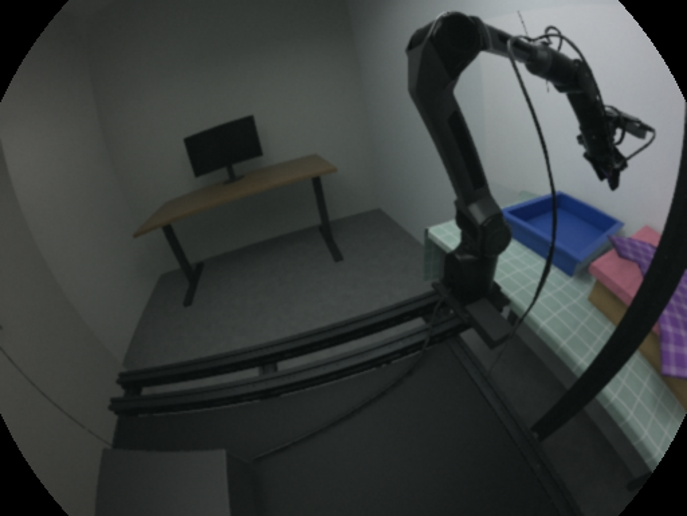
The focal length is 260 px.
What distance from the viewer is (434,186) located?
5.236ft

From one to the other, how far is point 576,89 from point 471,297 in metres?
0.411

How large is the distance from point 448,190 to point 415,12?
3.701 feet

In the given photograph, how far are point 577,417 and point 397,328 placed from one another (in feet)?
3.539

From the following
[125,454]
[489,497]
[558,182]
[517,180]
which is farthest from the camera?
[517,180]

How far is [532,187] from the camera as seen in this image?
843 millimetres

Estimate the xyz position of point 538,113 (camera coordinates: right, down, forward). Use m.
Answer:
(0.727, -0.537, 0.667)

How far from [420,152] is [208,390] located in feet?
5.679

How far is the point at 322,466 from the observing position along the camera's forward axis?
27.0 centimetres

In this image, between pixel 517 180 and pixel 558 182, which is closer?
pixel 558 182

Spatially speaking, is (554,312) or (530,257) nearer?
(554,312)

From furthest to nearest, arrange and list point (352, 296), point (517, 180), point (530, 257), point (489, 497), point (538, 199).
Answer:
point (352, 296)
point (517, 180)
point (538, 199)
point (530, 257)
point (489, 497)

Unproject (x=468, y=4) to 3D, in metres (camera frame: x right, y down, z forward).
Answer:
(0.554, -1.118, 0.654)

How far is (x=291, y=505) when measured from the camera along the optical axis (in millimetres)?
222

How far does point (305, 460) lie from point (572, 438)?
117.2cm

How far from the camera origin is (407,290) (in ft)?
5.279

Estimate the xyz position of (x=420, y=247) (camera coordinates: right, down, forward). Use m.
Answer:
(0.610, -0.080, 1.989)

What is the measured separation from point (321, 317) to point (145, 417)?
4.041 ft

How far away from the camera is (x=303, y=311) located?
5.286 ft

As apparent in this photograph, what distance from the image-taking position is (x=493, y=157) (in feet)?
3.300

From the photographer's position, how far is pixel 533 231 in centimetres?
51.1

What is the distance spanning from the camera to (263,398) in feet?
1.242

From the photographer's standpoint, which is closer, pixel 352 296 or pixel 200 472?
pixel 200 472
